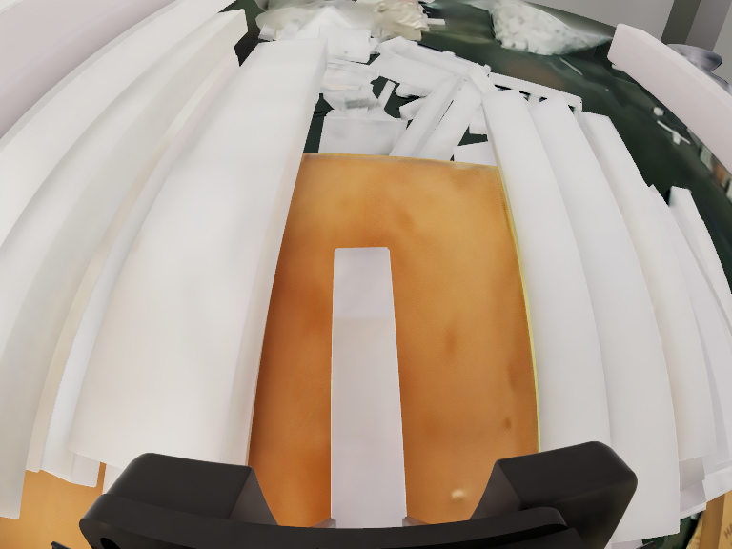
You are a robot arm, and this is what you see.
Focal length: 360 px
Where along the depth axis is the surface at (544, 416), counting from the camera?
21 centimetres.
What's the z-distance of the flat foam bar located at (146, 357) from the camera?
16 centimetres.
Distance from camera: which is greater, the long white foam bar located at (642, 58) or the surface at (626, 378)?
The long white foam bar located at (642, 58).
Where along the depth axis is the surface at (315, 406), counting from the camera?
21 centimetres.
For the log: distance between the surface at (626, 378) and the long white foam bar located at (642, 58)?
33 centimetres.
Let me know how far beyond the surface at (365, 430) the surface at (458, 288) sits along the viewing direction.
11 centimetres.
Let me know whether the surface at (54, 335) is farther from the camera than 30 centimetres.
No.
